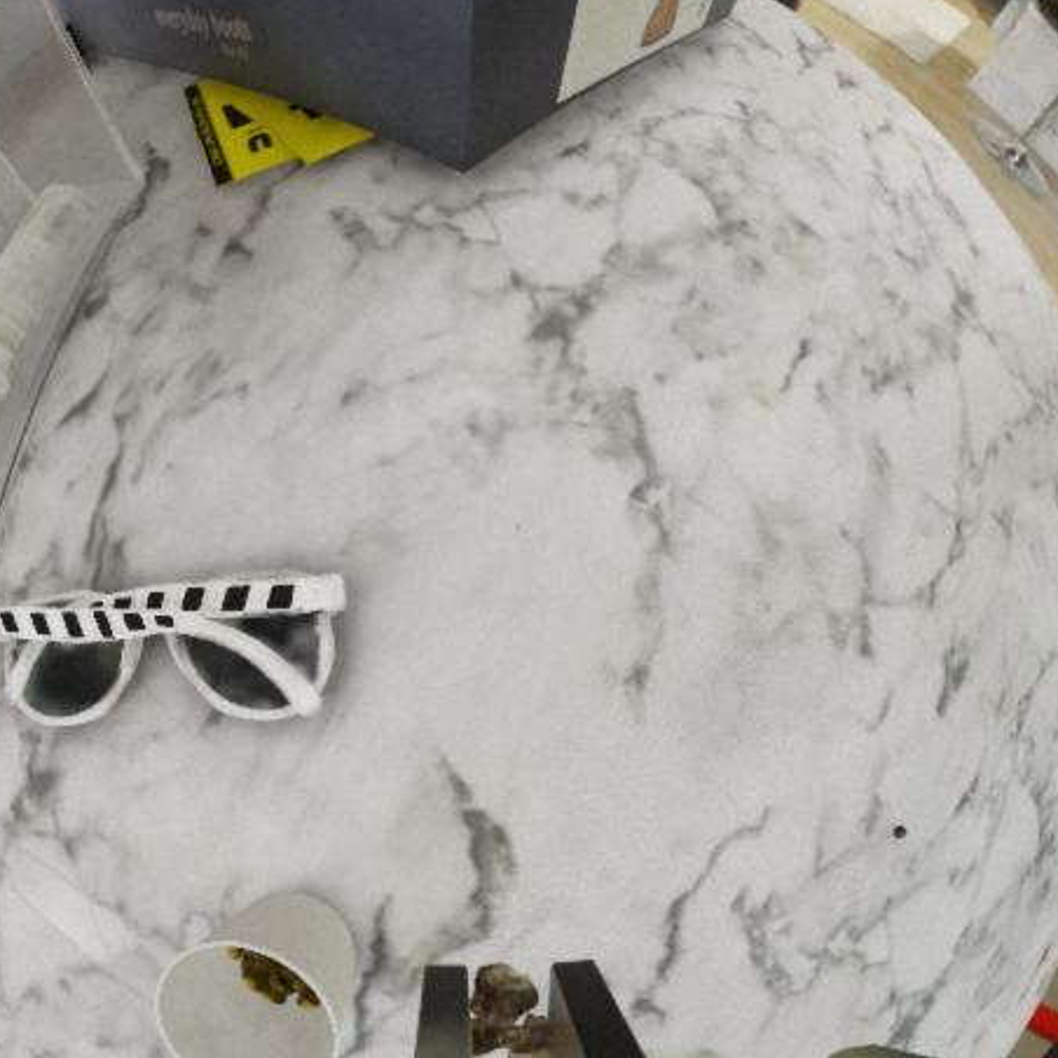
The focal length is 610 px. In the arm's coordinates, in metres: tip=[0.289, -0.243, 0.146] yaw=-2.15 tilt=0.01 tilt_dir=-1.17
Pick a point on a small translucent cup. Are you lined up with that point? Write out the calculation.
Small translucent cup: at (282, 1017)
Going straight down, the gripper lands at: (486, 881)
Offset right in the picture ≈ -0.061 m
Offset up in the picture ≈ -0.044 m
Picture right, in the arm's axes = (cos(yaw), sin(yaw)) = (cos(-2.15), sin(-2.15)) = (-0.547, -0.837)
Picture up, in the arm's axes = (-sin(yaw), cos(yaw)) = (0.837, -0.547)
Move = offset right × picture right + offset up × picture up = -0.061 × (-0.547, -0.837) + (-0.044) × (0.837, -0.547) = (-0.003, 0.075) m
New position = tip + move = (0.289, -0.243) + (-0.003, 0.075) = (0.286, -0.168) m
Length of the move = √((-0.003)² + 0.075²) = 0.075 m
Lined up (within 0.02 m)? 0.075 ≥ 0.02, so no
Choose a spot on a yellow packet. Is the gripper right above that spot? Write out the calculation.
Yellow packet: at (218, 104)
Going straight down, the gripper lands at: (486, 881)
Offset right in the picture ≈ -0.123 m
Offset up in the picture ≈ 0.323 m
Picture right, in the arm's axes = (cos(yaw), sin(yaw)) = (cos(-2.15), sin(-2.15)) = (-0.547, -0.837)
Picture up, in the arm's axes = (-sin(yaw), cos(yaw)) = (0.837, -0.547)
Move = offset right × picture right + offset up × picture up = -0.123 × (-0.547, -0.837) + 0.323 × (0.837, -0.547) = (0.338, -0.074) m
New position = tip + move = (0.289, -0.243) + (0.338, -0.074) = (0.627, -0.317) m
Length of the move = √(0.338² + (-0.074)²) = 0.346 m
Lined up (within 0.02 m)? 0.346 ≥ 0.02, so no
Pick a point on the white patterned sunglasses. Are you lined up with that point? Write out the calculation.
White patterned sunglasses: at (251, 670)
Going straight down, the gripper lands at: (486, 881)
Offset right in the picture ≈ -0.068 m
Offset up in the picture ≈ 0.062 m
Picture right, in the arm's axes = (cos(yaw), sin(yaw)) = (cos(-2.15), sin(-2.15)) = (-0.547, -0.837)
Picture up, in the arm's axes = (-sin(yaw), cos(yaw)) = (0.837, -0.547)
Move = offset right × picture right + offset up × picture up = -0.068 × (-0.547, -0.837) + 0.062 × (0.837, -0.547) = (0.089, 0.023) m
New position = tip + move = (0.289, -0.243) + (0.089, 0.023) = (0.378, -0.220) m
Length of the move = √(0.089² + 0.023²) = 0.092 m
Lined up (within 0.02 m)? 0.092 ≥ 0.02, so no
